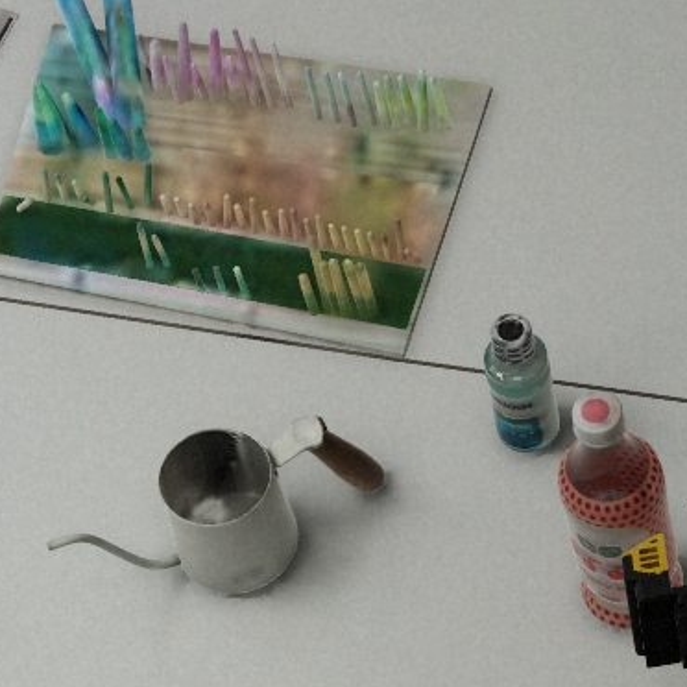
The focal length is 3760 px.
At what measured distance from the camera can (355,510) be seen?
2.399 m

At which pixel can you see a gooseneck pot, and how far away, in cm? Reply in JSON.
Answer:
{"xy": [228, 542], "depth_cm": 232.5}

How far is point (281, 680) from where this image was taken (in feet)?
7.680

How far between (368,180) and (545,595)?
1.117 feet

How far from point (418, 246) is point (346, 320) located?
0.237ft

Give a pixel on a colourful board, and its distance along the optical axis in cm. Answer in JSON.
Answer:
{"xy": [294, 235], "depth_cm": 250.4}

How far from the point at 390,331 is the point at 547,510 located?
0.170 meters

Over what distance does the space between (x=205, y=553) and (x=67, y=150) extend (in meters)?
0.368

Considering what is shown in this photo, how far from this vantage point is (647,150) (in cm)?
251.8

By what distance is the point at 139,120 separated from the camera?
8.431 feet

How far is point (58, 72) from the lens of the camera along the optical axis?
2612mm

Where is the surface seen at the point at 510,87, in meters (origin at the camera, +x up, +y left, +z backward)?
(0.175, -0.114, -2.561)

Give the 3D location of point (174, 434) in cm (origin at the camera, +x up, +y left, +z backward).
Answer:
(-5.9, 11.0, -244.9)

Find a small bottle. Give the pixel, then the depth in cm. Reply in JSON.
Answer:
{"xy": [519, 418], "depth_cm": 236.5}

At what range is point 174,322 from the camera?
249.6cm

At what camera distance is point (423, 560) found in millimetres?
2372

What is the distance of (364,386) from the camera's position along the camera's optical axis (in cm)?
244.8
